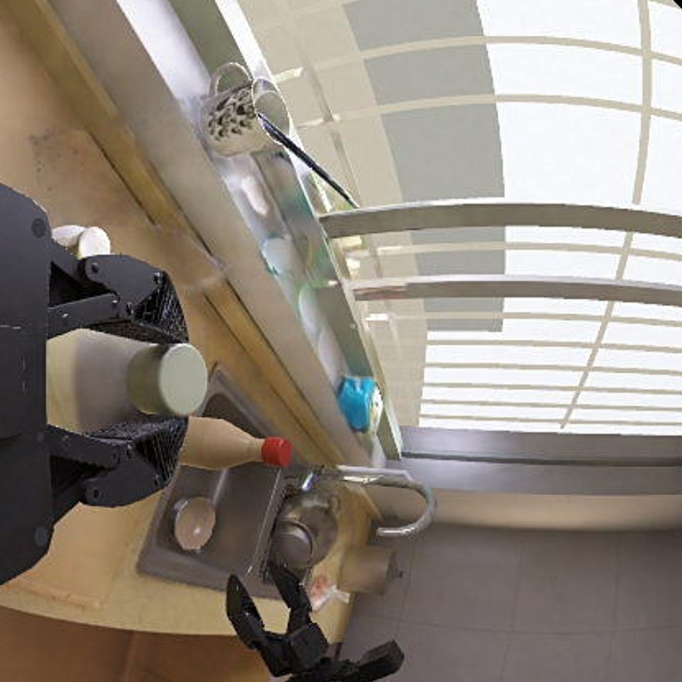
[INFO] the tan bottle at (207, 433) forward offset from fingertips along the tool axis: 21.5 cm
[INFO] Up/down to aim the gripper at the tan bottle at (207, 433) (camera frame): down
